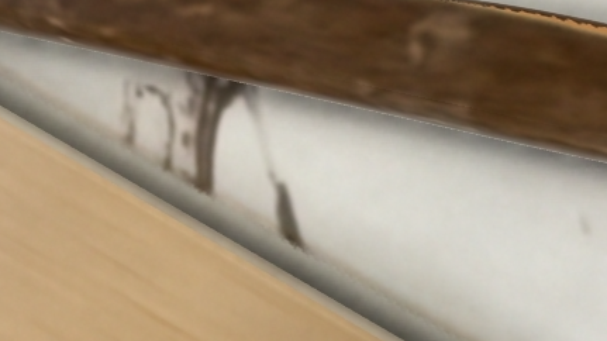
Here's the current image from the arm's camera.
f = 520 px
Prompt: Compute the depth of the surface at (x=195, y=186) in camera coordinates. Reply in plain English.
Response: It's about 16.0cm away.

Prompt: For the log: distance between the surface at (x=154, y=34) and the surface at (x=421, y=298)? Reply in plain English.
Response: About 10.0cm.

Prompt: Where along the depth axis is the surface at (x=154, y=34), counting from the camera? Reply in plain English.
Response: 14.5cm or so.

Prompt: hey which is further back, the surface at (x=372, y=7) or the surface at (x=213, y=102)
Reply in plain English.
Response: That's the surface at (x=213, y=102).

